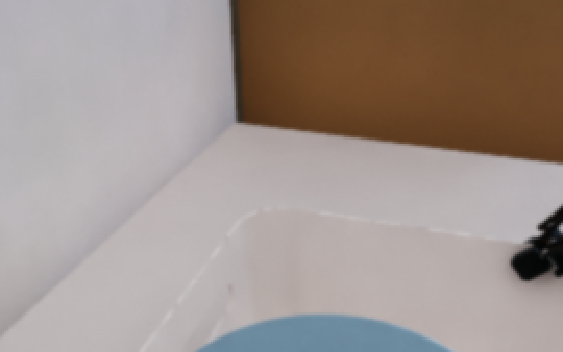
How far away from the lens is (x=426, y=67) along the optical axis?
2.630ft

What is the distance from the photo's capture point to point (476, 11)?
2.478 ft

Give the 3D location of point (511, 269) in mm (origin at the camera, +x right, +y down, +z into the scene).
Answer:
(154, 63, 396)

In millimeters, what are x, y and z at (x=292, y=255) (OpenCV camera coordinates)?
(9, 60, 445)

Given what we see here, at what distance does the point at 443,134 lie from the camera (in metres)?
0.829

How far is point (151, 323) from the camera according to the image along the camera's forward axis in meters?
0.493

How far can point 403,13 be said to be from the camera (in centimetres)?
78.5

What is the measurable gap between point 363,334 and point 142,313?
0.450 meters

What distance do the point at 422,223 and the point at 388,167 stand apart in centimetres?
13.8

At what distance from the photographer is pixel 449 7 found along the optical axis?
76.4 cm

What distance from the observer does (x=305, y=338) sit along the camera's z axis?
0.276ft

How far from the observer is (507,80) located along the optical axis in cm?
77.4

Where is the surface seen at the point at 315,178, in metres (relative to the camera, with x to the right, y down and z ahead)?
(0.042, 0.005, 0.733)

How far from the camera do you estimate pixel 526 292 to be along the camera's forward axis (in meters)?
0.398
